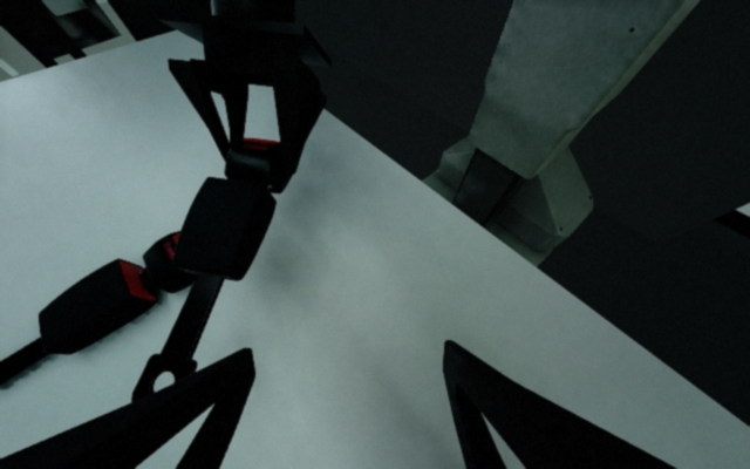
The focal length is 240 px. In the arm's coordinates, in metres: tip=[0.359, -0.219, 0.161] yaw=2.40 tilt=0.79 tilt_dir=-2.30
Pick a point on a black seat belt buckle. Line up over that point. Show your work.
Black seat belt buckle: pixel (81, 321)
Where the gripper would land: (363, 366)
Gap right in the picture ≈ -0.229 m
Gap up in the picture ≈ 0.029 m
Picture right, in the arm's axes = (cos(yaw), sin(yaw)) = (cos(2.40), sin(2.40)) = (-0.737, 0.675)
Picture up, in the arm's axes = (-sin(yaw), cos(yaw)) = (-0.675, -0.737)
Move = gap right × picture right + gap up × picture up = -0.229 × (-0.737, 0.675) + 0.029 × (-0.675, -0.737) = (0.149, -0.176) m
Goal = tip + move = (0.359, -0.219) + (0.149, -0.176) = (0.508, -0.395) m
Distance to move = √(0.149² + (-0.176)²) = 0.231 m
Lined up already (within 0.02 m)? 0.231 ≥ 0.02, so no
